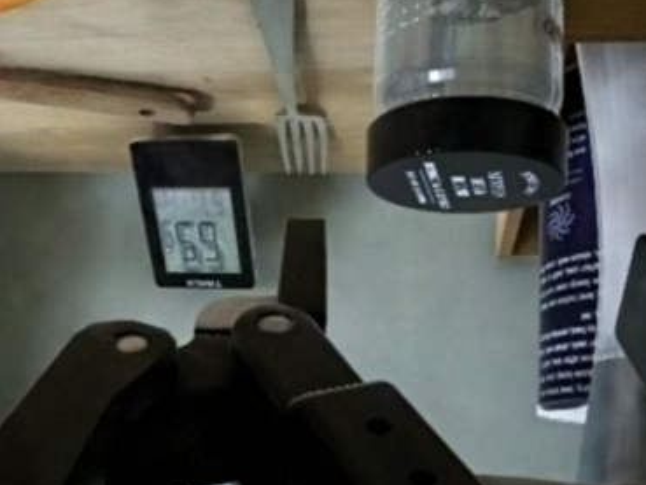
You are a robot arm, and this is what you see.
1. I want to know how far the wooden spoon @ (48, 95) is from the camera. Measure in centimeters. Digits only.
43.5
2. Determine whether point (359, 356) or point (349, 51) is closer to the camera.
point (349, 51)
3. Please estimate how far point (522, 310) lies from the wooden spoon @ (48, 95). Measure in centimeters. Digits only.
28.0
4. Please tell me whether point (340, 443) or point (466, 288) is farther from the camera.
point (466, 288)
